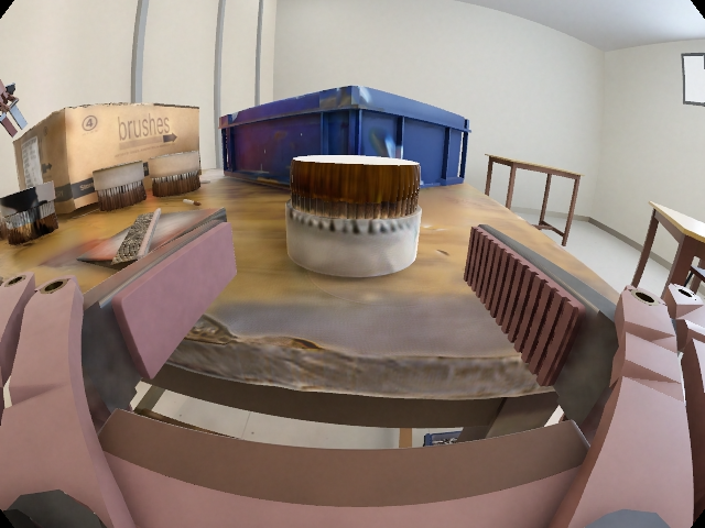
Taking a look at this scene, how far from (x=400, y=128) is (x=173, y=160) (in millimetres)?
309

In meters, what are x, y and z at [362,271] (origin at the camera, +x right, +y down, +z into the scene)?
(0.005, 0.004, 0.150)

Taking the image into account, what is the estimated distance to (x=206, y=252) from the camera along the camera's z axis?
0.08 metres

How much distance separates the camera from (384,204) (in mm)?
142

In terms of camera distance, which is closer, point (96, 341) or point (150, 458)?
point (150, 458)

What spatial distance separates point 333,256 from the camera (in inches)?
5.79

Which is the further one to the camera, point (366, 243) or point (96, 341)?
point (366, 243)

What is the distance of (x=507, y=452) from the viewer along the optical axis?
1.8 centimetres

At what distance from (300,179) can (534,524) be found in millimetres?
152

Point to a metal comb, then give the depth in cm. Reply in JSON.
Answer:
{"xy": [140, 234], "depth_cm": 17.7}

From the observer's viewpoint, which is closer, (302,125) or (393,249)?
(393,249)

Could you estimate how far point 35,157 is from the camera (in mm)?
256

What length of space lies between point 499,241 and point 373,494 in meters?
0.08

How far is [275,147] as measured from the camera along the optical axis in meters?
0.38

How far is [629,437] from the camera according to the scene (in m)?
0.01

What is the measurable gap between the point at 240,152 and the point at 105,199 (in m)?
0.24

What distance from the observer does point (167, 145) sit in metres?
0.45

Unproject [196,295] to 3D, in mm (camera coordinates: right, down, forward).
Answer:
(-41, 8, 71)
